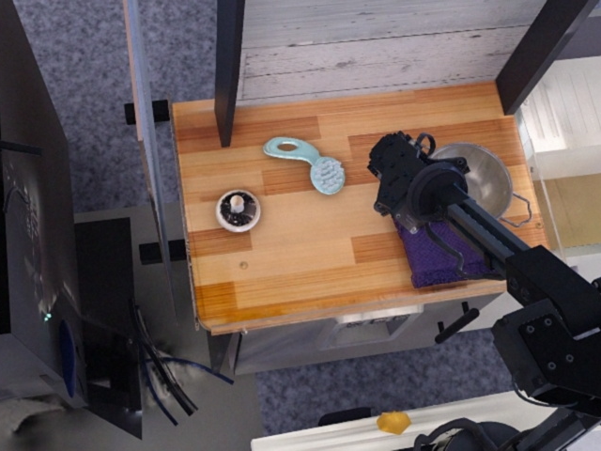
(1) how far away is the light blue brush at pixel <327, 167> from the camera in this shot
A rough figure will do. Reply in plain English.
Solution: Looking through the camera, the light blue brush at pixel <327, 167> is about 92 centimetres away.
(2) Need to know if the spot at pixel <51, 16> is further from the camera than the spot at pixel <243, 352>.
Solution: Yes
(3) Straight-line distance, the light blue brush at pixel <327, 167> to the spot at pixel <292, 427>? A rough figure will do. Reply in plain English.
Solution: distance from the light blue brush at pixel <327, 167> to the spot at pixel <292, 427> is roughly 59 centimetres
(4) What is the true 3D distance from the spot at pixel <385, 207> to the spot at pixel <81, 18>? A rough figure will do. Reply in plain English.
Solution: The direct distance between the spot at pixel <385, 207> and the spot at pixel <81, 18> works out to 109 centimetres.
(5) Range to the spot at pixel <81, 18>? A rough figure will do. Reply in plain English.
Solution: Along the camera's viewing axis, the spot at pixel <81, 18> is 157 centimetres out.
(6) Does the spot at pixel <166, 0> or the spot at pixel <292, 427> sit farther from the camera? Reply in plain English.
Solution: When the spot at pixel <166, 0> and the spot at pixel <292, 427> are compared by camera distance, the farther is the spot at pixel <166, 0>.
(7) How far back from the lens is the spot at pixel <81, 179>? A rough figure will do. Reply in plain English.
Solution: From the viewpoint of this photo, the spot at pixel <81, 179> is 146 centimetres away.
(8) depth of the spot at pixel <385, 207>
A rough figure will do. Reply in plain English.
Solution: Judging by eye, the spot at pixel <385, 207> is 67 centimetres from the camera.
